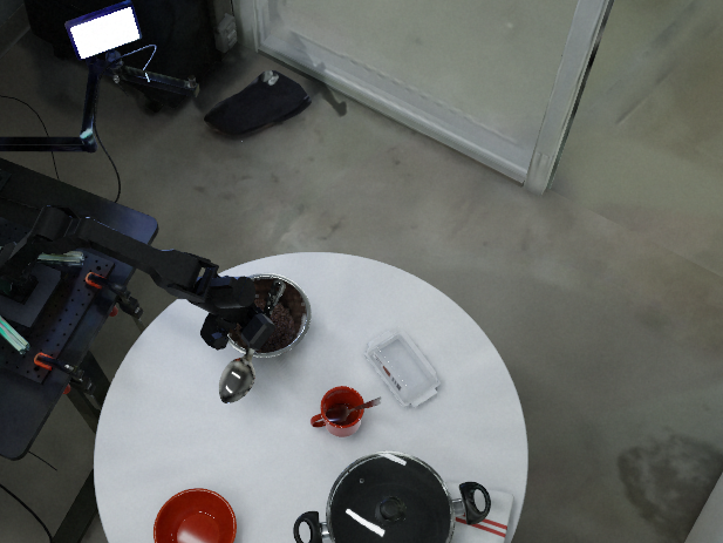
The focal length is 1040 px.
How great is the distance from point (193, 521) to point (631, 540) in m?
1.325

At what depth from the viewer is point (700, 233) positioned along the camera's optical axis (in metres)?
3.296

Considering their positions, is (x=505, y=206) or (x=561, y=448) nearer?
(x=561, y=448)

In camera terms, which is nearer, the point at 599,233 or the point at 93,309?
the point at 93,309

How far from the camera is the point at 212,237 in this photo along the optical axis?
3.255 metres

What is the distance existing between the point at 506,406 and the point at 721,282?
1.288m

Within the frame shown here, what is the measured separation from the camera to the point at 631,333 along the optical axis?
3.133m

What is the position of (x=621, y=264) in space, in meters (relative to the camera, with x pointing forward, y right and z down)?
(3.240, 0.811, -0.022)

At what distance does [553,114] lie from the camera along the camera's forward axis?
117.34 inches

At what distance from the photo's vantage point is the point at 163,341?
230.1 centimetres

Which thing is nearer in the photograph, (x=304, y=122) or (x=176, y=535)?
(x=176, y=535)

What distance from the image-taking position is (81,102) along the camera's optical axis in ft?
11.412

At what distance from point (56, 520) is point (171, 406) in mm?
841

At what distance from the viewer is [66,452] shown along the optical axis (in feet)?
9.619

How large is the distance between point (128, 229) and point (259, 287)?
32.0 centimetres

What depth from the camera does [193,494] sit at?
2.102 meters

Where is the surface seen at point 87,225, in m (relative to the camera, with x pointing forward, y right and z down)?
(1.847, -0.486, -0.081)
